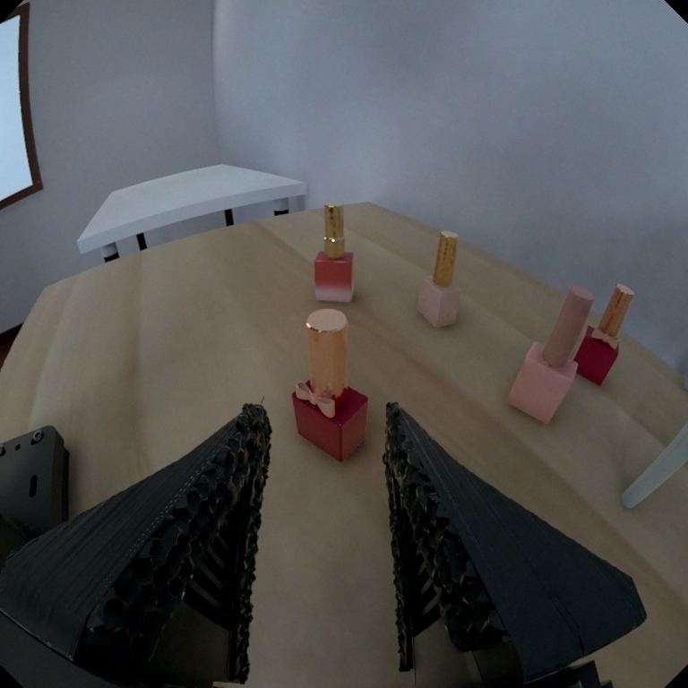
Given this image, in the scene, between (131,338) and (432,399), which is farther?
(131,338)

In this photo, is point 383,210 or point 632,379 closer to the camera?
point 632,379

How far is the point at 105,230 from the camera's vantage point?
22.25 inches

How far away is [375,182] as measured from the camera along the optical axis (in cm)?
54.9

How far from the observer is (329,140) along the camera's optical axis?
2.060 feet

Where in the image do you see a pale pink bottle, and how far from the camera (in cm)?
[437, 307], 24.1 cm

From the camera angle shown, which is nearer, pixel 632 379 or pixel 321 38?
pixel 632 379

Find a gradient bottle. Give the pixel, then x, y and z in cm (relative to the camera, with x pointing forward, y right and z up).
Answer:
(333, 285), at (27.1, -0.9, 5.0)

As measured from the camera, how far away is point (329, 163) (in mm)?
663

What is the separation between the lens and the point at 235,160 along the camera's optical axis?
1379 mm

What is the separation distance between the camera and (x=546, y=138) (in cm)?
25.5

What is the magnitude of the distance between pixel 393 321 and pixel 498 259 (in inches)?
8.53

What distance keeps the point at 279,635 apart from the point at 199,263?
374 mm

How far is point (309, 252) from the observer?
375 mm

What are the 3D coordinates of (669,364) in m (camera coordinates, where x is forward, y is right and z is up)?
(0.210, 0.331, -0.020)

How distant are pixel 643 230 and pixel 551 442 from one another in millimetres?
238

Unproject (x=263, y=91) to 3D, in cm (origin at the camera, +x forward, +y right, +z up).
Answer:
(83.7, -27.0, 84.9)

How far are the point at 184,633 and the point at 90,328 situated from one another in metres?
0.32

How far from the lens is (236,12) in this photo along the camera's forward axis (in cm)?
81.2
